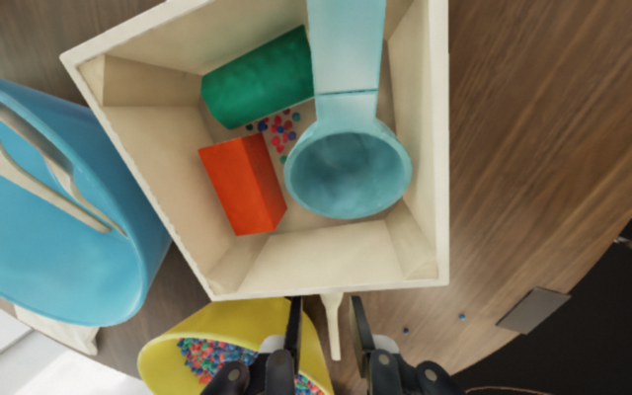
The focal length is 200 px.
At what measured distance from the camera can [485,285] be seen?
0.164 m

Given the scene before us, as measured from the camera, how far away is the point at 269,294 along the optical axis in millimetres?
112

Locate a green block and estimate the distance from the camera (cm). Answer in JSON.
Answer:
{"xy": [258, 93], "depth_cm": 9.7}

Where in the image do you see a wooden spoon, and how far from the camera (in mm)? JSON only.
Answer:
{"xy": [10, 168], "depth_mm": 122}

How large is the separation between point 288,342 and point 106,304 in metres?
0.161

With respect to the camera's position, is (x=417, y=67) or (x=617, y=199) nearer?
(x=417, y=67)

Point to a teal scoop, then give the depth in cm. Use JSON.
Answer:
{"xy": [356, 167], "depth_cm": 12.9}

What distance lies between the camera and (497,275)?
0.158 meters

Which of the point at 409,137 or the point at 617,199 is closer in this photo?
the point at 409,137

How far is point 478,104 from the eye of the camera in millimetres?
113

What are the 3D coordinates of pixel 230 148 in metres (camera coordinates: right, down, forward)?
(-0.047, -0.027, 0.109)

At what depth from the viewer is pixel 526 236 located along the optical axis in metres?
0.141

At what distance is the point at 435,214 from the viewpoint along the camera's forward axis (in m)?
0.079

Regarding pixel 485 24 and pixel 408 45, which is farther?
pixel 485 24

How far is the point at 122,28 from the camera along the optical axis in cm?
6.7

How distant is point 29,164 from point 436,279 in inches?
11.93

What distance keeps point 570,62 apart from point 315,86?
5.37 inches

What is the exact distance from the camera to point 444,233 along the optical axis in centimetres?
8.2

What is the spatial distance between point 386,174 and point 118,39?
126mm

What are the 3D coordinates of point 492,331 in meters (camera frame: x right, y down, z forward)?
(0.163, 0.123, 0.183)

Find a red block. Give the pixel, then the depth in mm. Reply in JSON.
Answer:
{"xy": [233, 161], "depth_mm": 112}
